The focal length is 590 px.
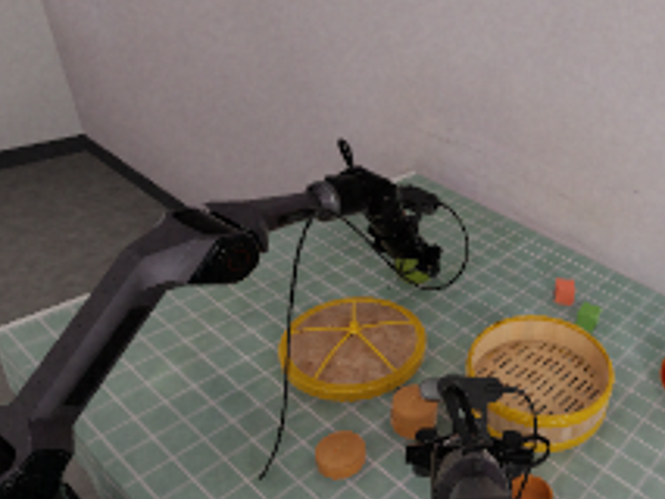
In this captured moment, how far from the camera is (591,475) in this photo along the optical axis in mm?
712

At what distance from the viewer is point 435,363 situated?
0.926 m

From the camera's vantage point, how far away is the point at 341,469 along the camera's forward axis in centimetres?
77.0

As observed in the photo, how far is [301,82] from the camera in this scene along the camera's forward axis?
175.6 cm

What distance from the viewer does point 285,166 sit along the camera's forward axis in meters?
2.008

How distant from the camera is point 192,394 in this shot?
0.938m

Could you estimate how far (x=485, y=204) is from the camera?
133.4cm

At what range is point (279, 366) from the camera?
3.161ft
